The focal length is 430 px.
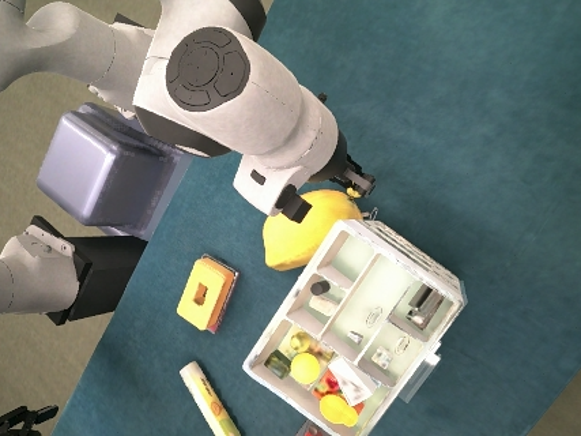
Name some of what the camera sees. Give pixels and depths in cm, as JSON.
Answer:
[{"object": "yellow sponge block", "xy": [192, 296], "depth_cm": 78.3}]

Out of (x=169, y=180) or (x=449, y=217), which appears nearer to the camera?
(x=449, y=217)

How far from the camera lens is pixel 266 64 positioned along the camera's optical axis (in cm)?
33.9

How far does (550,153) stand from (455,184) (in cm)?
12.6

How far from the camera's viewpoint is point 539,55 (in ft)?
2.027

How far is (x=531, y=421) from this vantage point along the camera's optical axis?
0.612 meters

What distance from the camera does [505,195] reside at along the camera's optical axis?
2.069ft

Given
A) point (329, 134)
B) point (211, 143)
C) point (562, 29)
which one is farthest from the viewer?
point (562, 29)

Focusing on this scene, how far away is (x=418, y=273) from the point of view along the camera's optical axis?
45.6 cm

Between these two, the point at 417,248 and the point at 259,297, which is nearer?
the point at 417,248

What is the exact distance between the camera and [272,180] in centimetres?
45.3

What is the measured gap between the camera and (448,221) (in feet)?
2.163

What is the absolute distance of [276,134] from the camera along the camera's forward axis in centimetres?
37.4

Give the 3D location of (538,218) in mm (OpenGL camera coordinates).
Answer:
(339, -1, -615)

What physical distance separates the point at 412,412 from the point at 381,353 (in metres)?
0.243

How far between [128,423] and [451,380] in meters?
0.651

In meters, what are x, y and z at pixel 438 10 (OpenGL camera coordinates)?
(0.224, 0.314, -0.671)

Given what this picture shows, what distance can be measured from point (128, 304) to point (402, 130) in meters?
0.642
